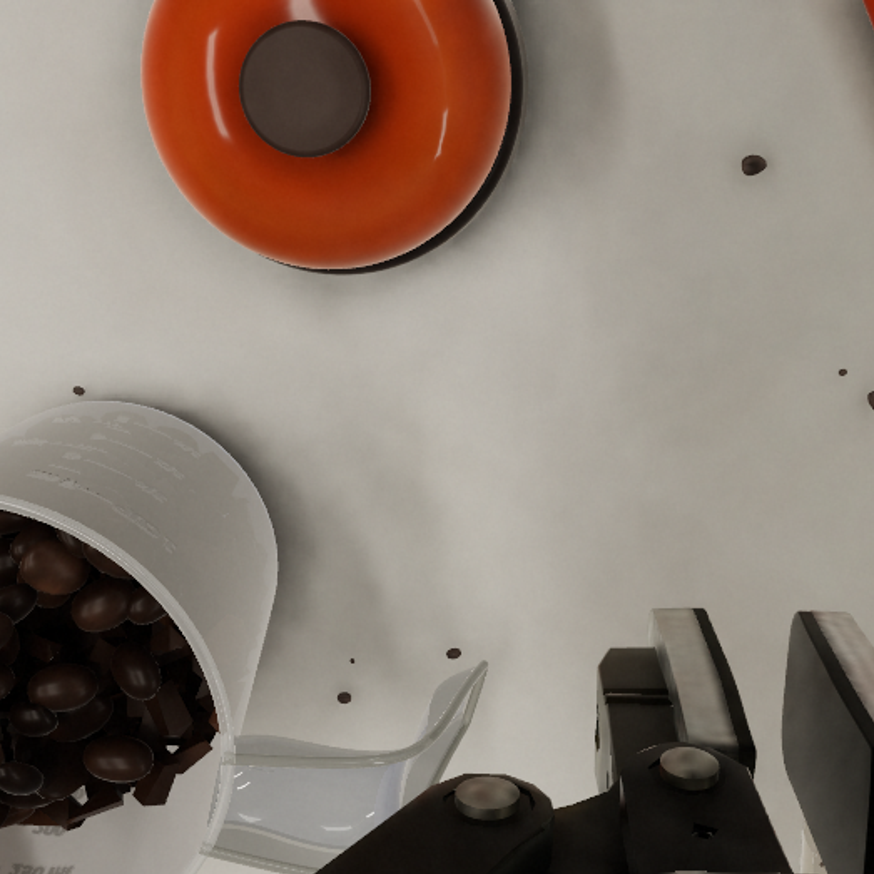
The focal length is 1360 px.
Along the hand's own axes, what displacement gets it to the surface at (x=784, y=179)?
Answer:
In the end effector's own frame, reaching the surface at (x=784, y=179) takes a move of 1.0 inches to the right, 2.0 inches up and 4.6 inches forward.
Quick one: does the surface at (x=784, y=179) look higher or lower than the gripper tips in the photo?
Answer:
In the photo, the surface at (x=784, y=179) appears higher than the gripper tips.
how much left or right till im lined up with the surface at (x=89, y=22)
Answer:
4.2 inches to the left to line up with the surface at (x=89, y=22).
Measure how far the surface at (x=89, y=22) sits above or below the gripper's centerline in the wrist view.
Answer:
I'd say 3.2 inches up.
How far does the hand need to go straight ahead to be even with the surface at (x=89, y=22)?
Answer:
4.8 inches.
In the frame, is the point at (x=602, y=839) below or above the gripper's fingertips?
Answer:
The point at (x=602, y=839) appears below the gripper's fingertips in the frame.
